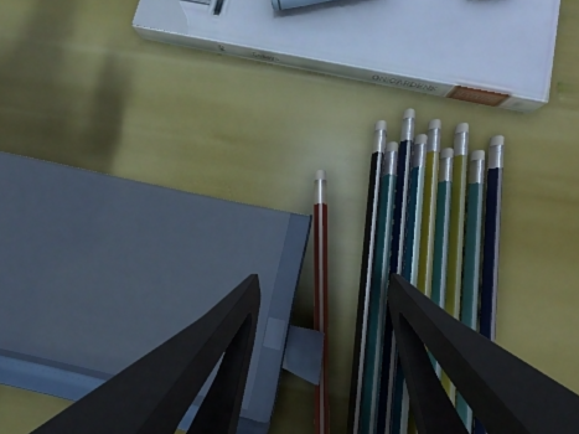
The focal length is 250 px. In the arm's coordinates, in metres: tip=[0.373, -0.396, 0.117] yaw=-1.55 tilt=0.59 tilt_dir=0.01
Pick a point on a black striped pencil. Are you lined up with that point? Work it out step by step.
Black striped pencil: at (377, 179)
Where the gripper would land: (323, 275)
Gap right in the image ≈ 0.030 m
Gap up in the image ≈ 0.050 m
Image right, in the arm's axes = (cos(yaw), sin(yaw)) = (cos(-1.55), sin(-1.55)) = (0.021, -1.000)
Image up, in the arm's axes = (-sin(yaw), cos(yaw)) = (1.000, 0.021)
Move = gap right · image right + gap up · image up = 0.030 · (0.021, -1.000) + 0.050 · (1.000, 0.021) = (0.051, -0.029) m
Target = tip + move = (0.373, -0.396) + (0.051, -0.029) = (0.424, -0.425) m
Distance to move = √(0.051² + (-0.029)²) = 0.059 m
Lined up (within 0.02 m)? 0.059 ≥ 0.02, so no
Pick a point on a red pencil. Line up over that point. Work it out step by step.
Red pencil: at (324, 295)
Where the gripper would land: (323, 275)
Gap right in the image ≈ 0.001 m
Gap up in the image ≈ -0.010 m
Image right, in the arm's axes = (cos(yaw), sin(yaw)) = (cos(-1.55), sin(-1.55)) = (0.021, -1.000)
Image up, in the arm's axes = (-sin(yaw), cos(yaw)) = (1.000, 0.021)
Move = gap right · image right + gap up · image up = 0.001 · (0.021, -1.000) + (-0.010) · (1.000, 0.021) = (-0.010, -0.001) m
Target = tip + move = (0.373, -0.396) + (-0.010, -0.001) = (0.363, -0.397) m
Distance to move = √((-0.010)² + (-0.001)²) = 0.010 m
Lined up before moving (within 0.02 m)? 0.010 < 0.02, so yes
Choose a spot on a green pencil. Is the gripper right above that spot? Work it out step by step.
Green pencil: at (437, 262)
Where the gripper would land: (323, 275)
Gap right in the image ≈ 0.060 m
Gap up in the image ≈ 0.006 m
Image right, in the arm's axes = (cos(yaw), sin(yaw)) = (cos(-1.55), sin(-1.55)) = (0.021, -1.000)
Image up, in the arm's axes = (-sin(yaw), cos(yaw)) = (1.000, 0.021)
Move = gap right · image right + gap up · image up = 0.060 · (0.021, -1.000) + 0.006 · (1.000, 0.021) = (0.007, -0.060) m
Target = tip + move = (0.373, -0.396) + (0.007, -0.060) = (0.380, -0.456) m
Distance to move = √(0.007² + (-0.060)²) = 0.060 m
Lined up (within 0.02 m)? 0.060 ≥ 0.02, so no
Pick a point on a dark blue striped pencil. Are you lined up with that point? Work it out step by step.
Dark blue striped pencil: at (495, 143)
Where the gripper would land: (323, 275)
Gap right in the image ≈ 0.097 m
Gap up in the image ≈ 0.071 m
Image right, in the arm's axes = (cos(yaw), sin(yaw)) = (cos(-1.55), sin(-1.55)) = (0.021, -1.000)
Image up, in the arm's axes = (-sin(yaw), cos(yaw)) = (1.000, 0.021)
Move = gap right · image right + gap up · image up = 0.097 · (0.021, -1.000) + 0.071 · (1.000, 0.021) = (0.073, -0.096) m
Target = tip + move = (0.373, -0.396) + (0.073, -0.096) = (0.446, -0.492) m
Distance to move = √(0.073² + (-0.096)²) = 0.121 m
Lined up (within 0.02 m)? 0.121 ≥ 0.02, so no
